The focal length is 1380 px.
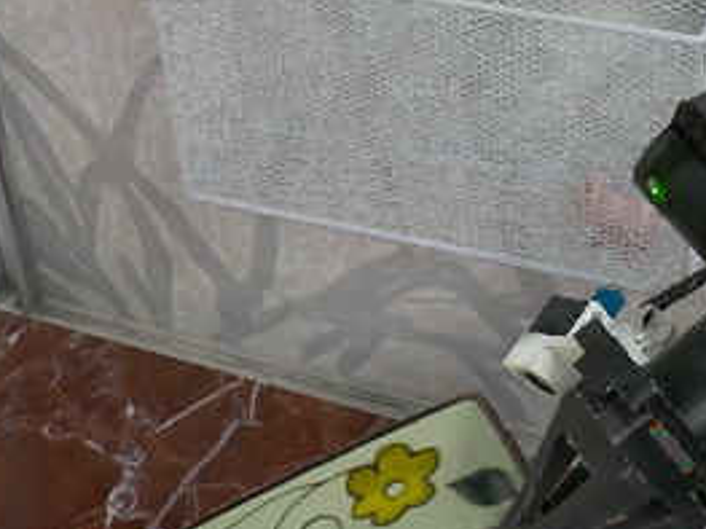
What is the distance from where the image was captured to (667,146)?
0.609 meters

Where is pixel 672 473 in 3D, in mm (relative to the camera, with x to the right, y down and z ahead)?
(130, 85, 566)

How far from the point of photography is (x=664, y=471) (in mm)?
565

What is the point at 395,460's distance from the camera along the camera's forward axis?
68.9cm

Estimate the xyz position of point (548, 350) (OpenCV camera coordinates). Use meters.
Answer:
(0.094, 0.041, 0.665)

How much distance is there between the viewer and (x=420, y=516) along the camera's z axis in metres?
0.654

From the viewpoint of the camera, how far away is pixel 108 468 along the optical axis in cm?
99.6

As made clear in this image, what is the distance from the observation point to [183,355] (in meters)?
1.163

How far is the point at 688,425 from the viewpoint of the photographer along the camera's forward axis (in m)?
0.570

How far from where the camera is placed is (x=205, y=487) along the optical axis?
0.976 meters

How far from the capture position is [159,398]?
105.3 centimetres
